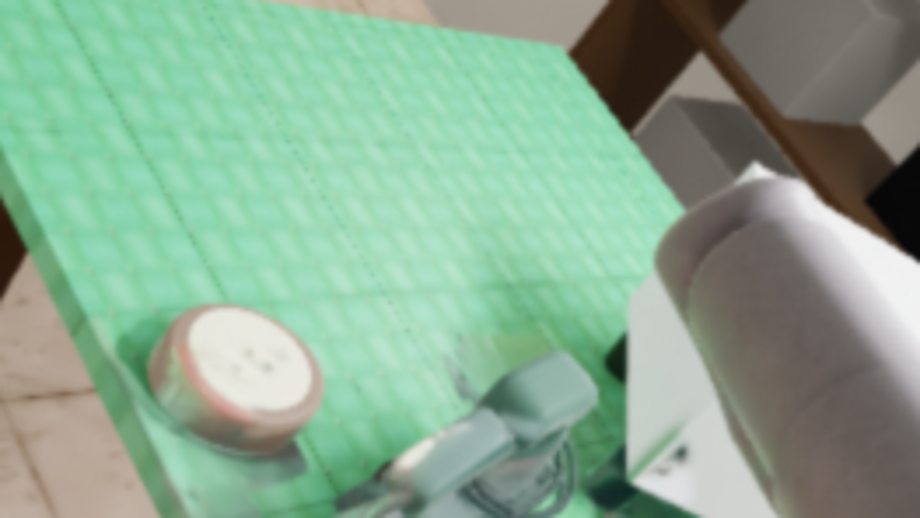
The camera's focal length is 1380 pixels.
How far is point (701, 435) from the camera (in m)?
1.121
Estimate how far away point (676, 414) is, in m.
1.136
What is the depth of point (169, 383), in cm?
96.4
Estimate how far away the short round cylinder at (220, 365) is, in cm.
97.4
